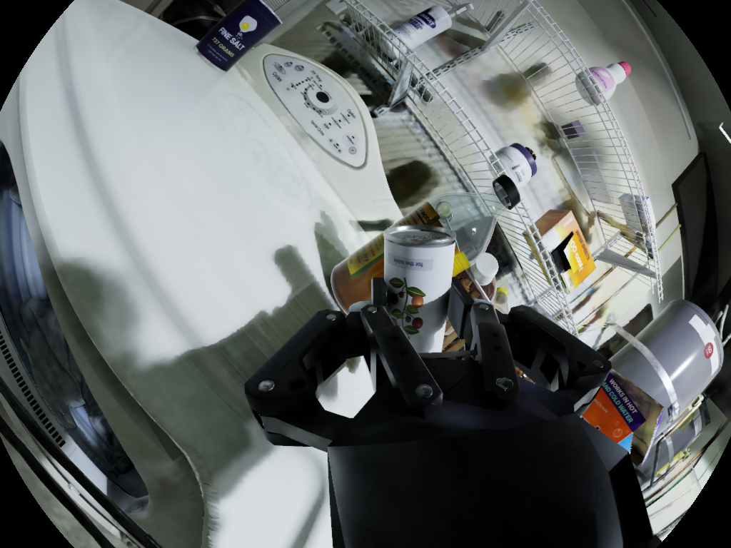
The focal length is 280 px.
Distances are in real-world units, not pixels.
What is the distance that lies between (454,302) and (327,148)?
17.90 inches

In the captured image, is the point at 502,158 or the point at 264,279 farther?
the point at 502,158

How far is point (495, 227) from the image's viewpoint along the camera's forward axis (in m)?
0.84

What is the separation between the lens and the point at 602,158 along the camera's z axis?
0.70 meters

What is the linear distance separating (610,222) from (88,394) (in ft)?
4.91

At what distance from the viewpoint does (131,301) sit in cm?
10.5

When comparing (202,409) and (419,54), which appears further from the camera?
(419,54)

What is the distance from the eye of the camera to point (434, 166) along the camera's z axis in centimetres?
79.8

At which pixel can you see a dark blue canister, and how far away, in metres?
(243, 30), 0.285 metres

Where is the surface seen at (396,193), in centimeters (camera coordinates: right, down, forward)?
(9.8, -25.3, 83.9)

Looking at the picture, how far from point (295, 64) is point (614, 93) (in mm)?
1163

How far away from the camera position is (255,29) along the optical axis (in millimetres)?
293

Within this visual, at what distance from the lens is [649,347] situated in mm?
637

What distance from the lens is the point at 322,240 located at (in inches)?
12.00

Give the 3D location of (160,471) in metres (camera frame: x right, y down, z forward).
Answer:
(-0.138, 0.133, 0.115)

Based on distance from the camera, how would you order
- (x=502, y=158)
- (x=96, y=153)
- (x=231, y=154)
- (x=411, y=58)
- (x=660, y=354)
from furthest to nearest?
(x=660, y=354), (x=502, y=158), (x=411, y=58), (x=231, y=154), (x=96, y=153)

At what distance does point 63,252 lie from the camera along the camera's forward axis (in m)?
0.08

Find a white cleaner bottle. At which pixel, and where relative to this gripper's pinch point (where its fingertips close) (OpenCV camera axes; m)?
(426,21), offset (0.123, -0.646, 0.305)

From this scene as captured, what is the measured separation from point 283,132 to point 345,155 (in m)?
0.13
